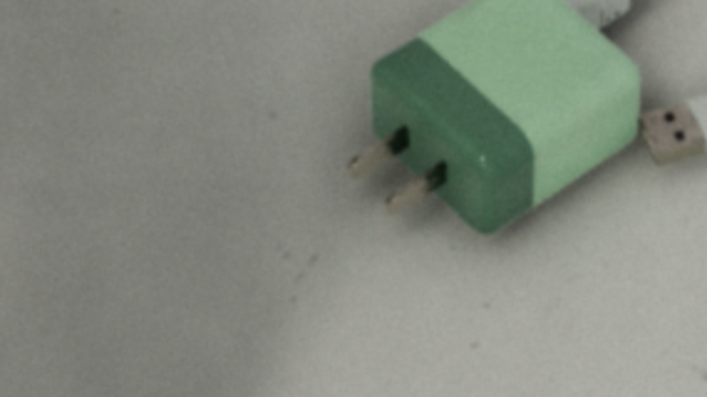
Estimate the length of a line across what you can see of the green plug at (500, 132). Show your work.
True span ≈ 4.5 cm
Edges: (430, 27), (545, 200)
Span in pixels = √((545 − 430)² + (200 − 27)²) = 208 px
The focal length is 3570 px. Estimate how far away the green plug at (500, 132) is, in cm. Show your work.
Depth = focal length × true span / span in pixels = 3570 × 4.5 / 208 = 77.2 cm
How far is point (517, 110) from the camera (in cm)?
75.8
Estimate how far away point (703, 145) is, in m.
0.783
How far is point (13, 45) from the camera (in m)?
0.799
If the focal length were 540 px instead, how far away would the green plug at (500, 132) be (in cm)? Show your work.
Depth = focal length × true span / span in pixels = 540 × 4.5 / 208 = 11.7 cm
